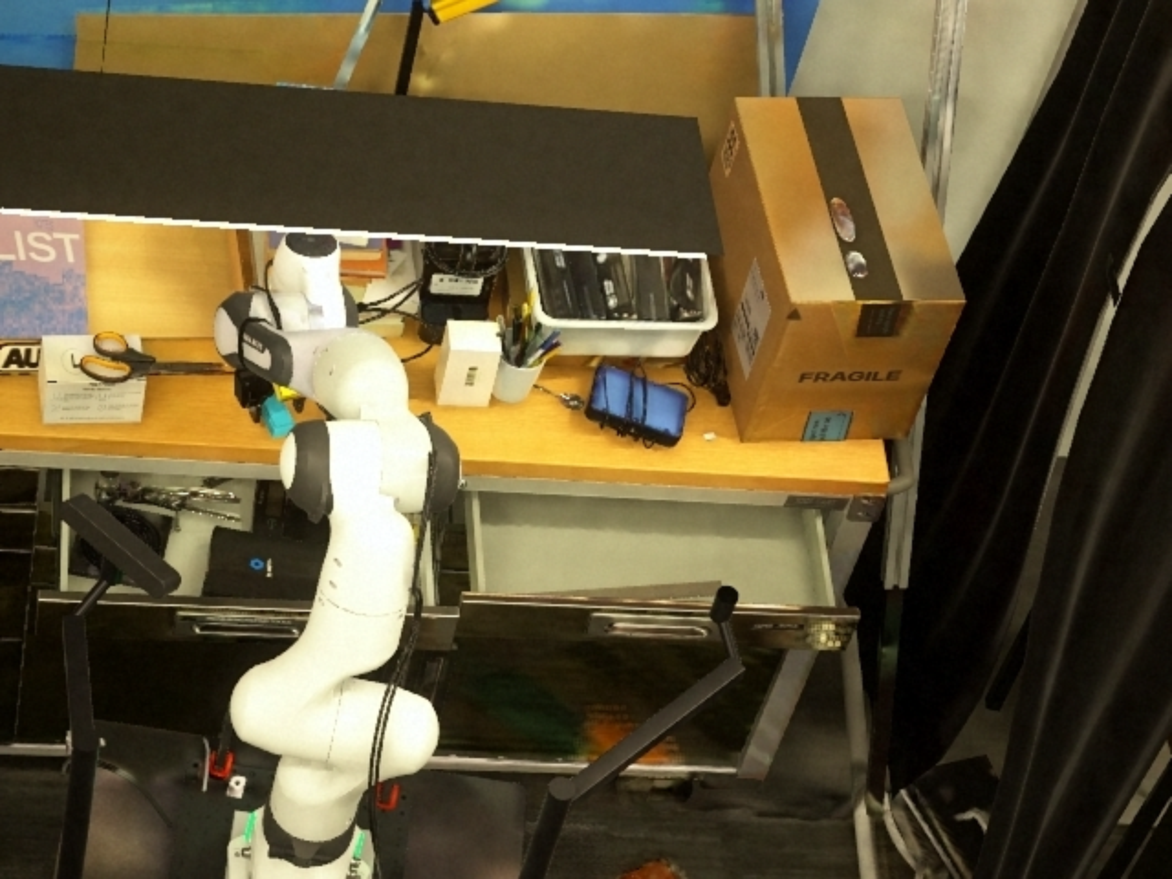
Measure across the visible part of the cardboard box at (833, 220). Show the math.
Actual span ≈ 49.5 cm
Opposite edges: (831, 97), (839, 441)
Span in the image = √((839 - 831)² + (441 - 97)²) = 344 px
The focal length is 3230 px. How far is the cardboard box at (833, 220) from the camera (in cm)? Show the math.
Distance = focal length · actual span / span in the image = 3230 · 49.5 / 344 = 464.8 cm
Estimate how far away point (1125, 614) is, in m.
4.329
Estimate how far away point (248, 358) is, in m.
4.099
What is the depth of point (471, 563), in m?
4.575
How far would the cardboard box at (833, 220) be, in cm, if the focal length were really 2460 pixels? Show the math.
Distance = focal length · actual span / span in the image = 2460 · 49.5 / 344 = 354.0 cm
